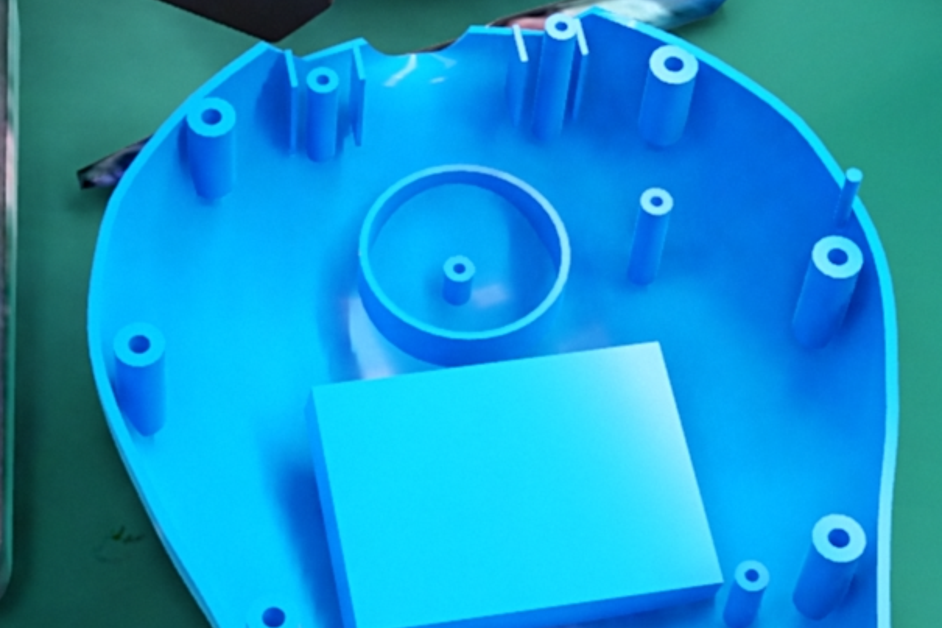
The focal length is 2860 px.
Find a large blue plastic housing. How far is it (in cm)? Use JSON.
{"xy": [408, 312], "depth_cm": 52.9}
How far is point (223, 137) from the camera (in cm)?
49.1
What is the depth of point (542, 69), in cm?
51.0
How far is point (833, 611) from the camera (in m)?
0.463
